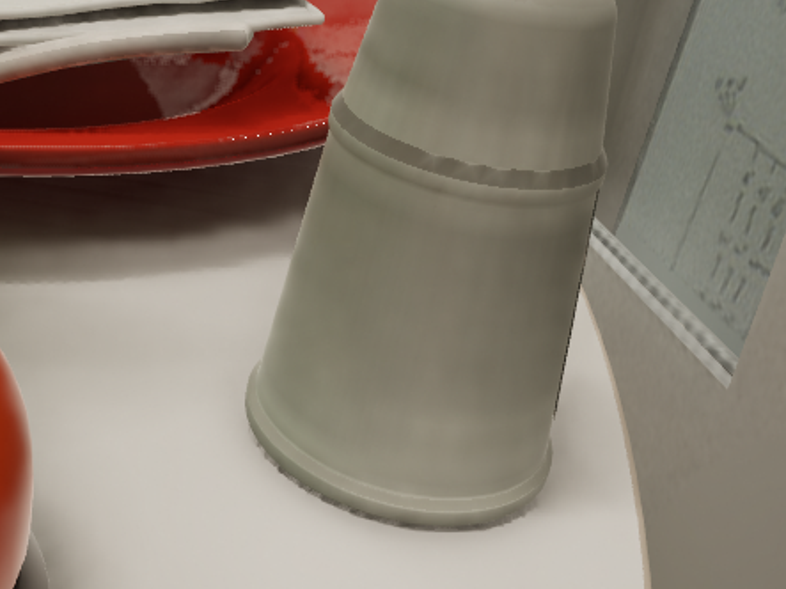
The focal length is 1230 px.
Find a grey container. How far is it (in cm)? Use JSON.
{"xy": [453, 73], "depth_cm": 14.7}
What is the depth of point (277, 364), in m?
0.173
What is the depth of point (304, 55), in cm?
30.2
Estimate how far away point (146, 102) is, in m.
0.287
